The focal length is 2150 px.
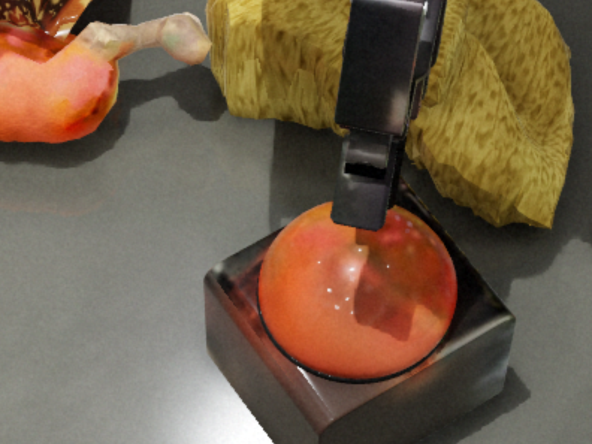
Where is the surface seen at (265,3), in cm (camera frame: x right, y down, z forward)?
(-1.5, -10.6, 104.6)

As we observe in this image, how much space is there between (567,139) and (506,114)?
5.0 centimetres

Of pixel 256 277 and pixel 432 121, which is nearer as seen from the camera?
pixel 256 277

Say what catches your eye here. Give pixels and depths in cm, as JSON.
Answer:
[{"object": "box", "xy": [328, 352], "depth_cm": 93.2}]

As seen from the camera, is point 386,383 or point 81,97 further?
point 81,97

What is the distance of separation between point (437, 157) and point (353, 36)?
0.791ft

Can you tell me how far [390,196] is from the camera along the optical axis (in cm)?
90.1

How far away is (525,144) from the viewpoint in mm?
1049

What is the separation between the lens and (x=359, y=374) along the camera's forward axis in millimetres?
938

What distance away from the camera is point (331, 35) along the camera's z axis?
104.4cm

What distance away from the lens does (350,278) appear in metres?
0.926

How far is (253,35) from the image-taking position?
1056 mm

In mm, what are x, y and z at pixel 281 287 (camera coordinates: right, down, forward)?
(-6, 29, 940)

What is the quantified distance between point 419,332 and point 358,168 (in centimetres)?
10.7

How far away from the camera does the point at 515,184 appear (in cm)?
104.9

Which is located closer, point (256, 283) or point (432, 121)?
point (256, 283)

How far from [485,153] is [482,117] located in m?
0.018

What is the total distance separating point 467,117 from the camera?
104.4 cm
